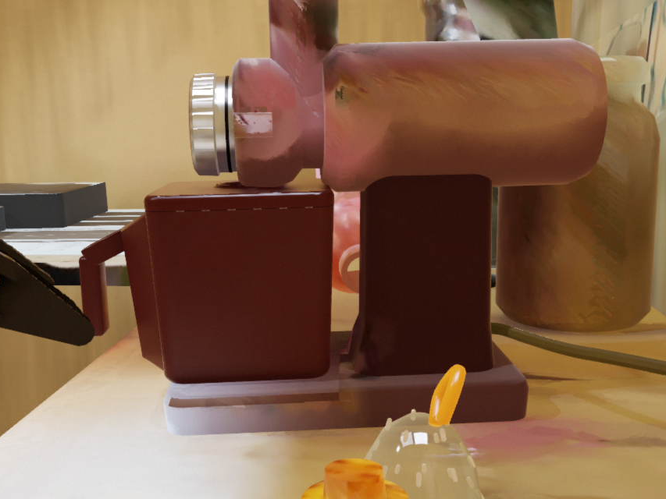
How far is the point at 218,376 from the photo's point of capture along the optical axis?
43.9 cm

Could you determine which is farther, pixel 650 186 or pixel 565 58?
pixel 650 186

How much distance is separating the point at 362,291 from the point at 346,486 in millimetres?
241

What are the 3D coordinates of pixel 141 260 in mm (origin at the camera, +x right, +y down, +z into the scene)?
(-105, 6, 442)

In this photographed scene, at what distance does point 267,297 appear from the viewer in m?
0.431

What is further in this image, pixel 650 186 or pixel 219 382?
pixel 650 186

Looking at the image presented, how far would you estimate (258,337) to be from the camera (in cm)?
43.5

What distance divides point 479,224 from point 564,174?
5.6 cm

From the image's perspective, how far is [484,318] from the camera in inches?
18.16

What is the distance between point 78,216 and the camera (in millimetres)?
1098

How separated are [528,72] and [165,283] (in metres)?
0.225

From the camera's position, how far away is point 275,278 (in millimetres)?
429

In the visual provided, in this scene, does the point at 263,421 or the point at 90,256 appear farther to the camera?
the point at 90,256

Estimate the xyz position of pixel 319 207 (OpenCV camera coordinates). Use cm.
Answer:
(-0.7, -2.3, 42.4)

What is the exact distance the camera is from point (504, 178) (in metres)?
0.452

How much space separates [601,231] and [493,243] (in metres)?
0.302

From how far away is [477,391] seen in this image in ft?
1.423
